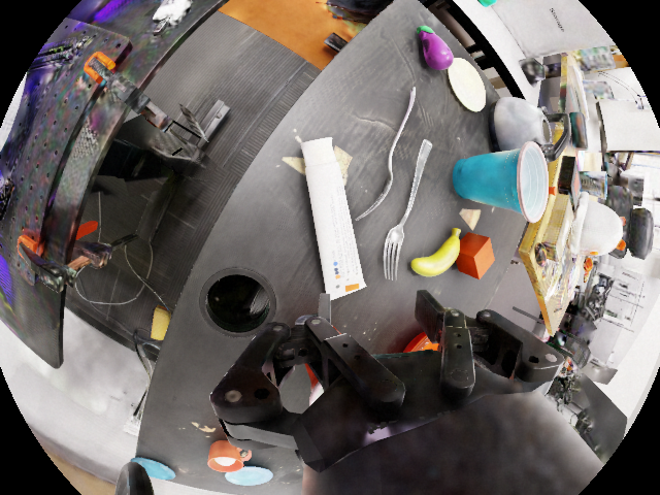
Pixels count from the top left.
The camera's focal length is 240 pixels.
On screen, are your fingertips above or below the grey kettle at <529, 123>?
Below.
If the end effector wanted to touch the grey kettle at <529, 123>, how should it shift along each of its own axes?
28 centimeters to the right, 21 centimeters up, 13 centimeters forward.
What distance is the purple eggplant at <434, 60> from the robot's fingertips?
31 centimeters.
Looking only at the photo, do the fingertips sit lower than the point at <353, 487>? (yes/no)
No.
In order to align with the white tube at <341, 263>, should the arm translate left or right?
Left.
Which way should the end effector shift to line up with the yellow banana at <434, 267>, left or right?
Right.
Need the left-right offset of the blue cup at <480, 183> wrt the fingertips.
16 centimeters to the right.
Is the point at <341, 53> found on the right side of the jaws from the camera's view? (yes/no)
No.
